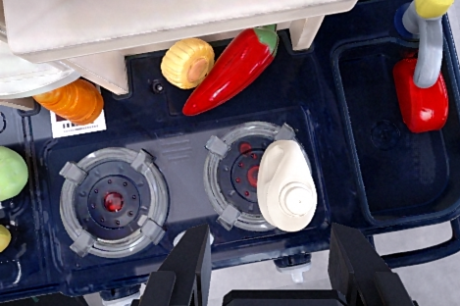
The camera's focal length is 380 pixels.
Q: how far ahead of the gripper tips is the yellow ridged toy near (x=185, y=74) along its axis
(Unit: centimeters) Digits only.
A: 13.0
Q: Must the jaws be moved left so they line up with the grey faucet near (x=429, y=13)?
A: No
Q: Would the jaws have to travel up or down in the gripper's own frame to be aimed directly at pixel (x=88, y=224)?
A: down
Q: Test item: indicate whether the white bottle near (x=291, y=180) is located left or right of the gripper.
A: right
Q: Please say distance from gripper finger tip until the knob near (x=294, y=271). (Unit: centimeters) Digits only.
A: 13.8
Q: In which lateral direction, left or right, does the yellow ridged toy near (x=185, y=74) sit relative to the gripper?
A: left
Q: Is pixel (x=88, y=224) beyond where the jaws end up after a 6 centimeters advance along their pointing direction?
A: Yes
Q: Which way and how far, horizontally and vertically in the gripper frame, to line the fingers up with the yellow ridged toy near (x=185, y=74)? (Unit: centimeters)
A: 5.4 to the left; 4.9 up
